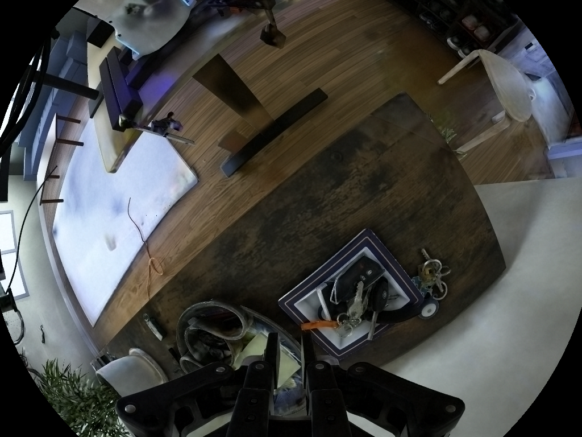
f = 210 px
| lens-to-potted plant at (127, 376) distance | 29.9 centimeters. |
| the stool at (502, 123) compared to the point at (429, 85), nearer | The stool at (502, 123). |
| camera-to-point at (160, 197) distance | 122.5 centimeters. |
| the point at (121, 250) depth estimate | 137.8 centimeters. |
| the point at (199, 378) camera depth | 6.7 centimeters. |
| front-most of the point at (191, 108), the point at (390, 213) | The point at (390, 213). |
